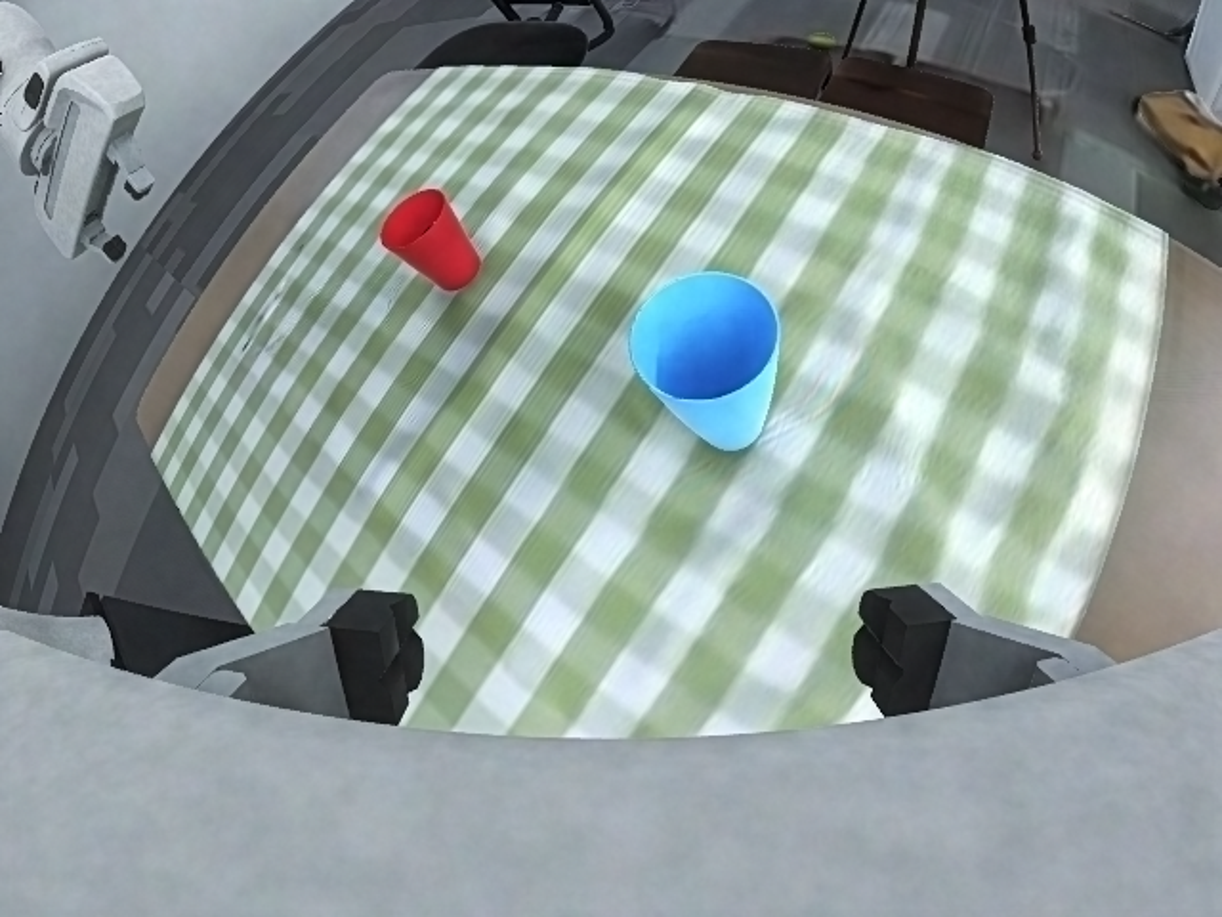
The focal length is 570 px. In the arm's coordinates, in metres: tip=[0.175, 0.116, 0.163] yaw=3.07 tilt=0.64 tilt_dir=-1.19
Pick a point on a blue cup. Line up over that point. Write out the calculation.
Blue cup: pixel (694, 369)
Where the gripper would land: (753, 650)
Offset right in the image ≈ -0.021 m
Offset up in the image ≈ 0.168 m
Image right, in the arm's axes = (cos(yaw), sin(yaw)) = (cos(3.07), sin(3.07)) = (-0.997, 0.072)
Image up, in the arm's axes = (-sin(yaw), cos(yaw)) = (-0.072, -0.997)
Move = offset right × image right + offset up × image up = -0.021 × (-0.997, 0.072) + 0.168 × (-0.072, -0.997) = (0.009, -0.169) m
Target = tip + move = (0.175, 0.116) + (0.009, -0.169) = (0.184, -0.053) m
Length of the move = √(0.009² + (-0.169)²) = 0.169 m
Already lined up (within 0.02 m)? 0.169 ≥ 0.02, so no
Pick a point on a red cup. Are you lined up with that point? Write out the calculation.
Red cup: pixel (442, 262)
Where the gripper would land: (753, 650)
Offset right in the image ≈ -0.224 m
Offset up in the image ≈ 0.310 m
Image right, in the arm's axes = (cos(yaw), sin(yaw)) = (cos(3.07), sin(3.07)) = (-0.997, 0.072)
Image up, in the arm's axes = (-sin(yaw), cos(yaw)) = (-0.072, -0.997)
Move = offset right × image right + offset up × image up = -0.224 × (-0.997, 0.072) + 0.310 × (-0.072, -0.997) = (0.201, -0.325) m
Target = tip + move = (0.175, 0.116) + (0.201, -0.325) = (0.376, -0.209) m
Length of the move = √(0.201² + (-0.325)²) = 0.382 m
Lined up (within 0.02 m)? 0.382 ≥ 0.02, so no
